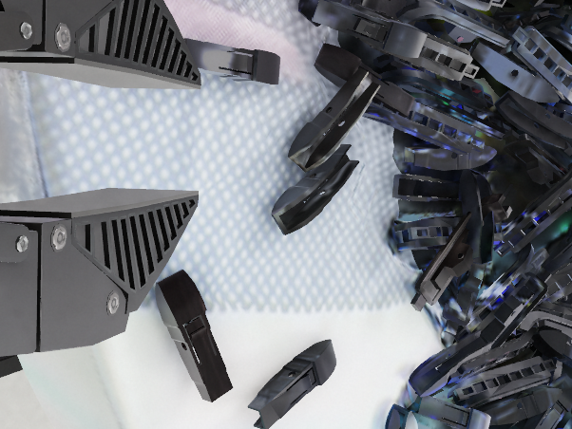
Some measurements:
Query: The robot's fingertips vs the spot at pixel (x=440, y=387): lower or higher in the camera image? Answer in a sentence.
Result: The robot's fingertips are higher in the camera image.
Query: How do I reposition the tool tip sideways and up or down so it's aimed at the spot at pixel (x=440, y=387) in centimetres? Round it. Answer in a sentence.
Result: Before approaching the spot at pixel (x=440, y=387), the arm must first move 8 centimeters to the right and 14 centimeters down.
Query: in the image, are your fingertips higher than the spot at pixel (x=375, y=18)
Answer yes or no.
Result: No.
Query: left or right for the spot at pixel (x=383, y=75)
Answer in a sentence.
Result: From the hand's current position, the spot at pixel (x=383, y=75) is to the right.
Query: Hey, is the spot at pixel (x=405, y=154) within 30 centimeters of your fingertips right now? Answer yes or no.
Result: yes
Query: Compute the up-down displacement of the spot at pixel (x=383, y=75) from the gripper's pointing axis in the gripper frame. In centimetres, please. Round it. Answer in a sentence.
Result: To line the gripper up with the spot at pixel (x=383, y=75) in its own frame, it must move 3 centimeters up.
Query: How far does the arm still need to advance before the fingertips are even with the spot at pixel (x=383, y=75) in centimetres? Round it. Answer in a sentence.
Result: Depth-wise, along the approach, the spot at pixel (x=383, y=75) lies in front of the fingers by 15 centimeters.
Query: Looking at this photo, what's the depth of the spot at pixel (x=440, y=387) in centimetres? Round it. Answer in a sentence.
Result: The distance between the lens and the spot at pixel (x=440, y=387) is 40 centimeters.
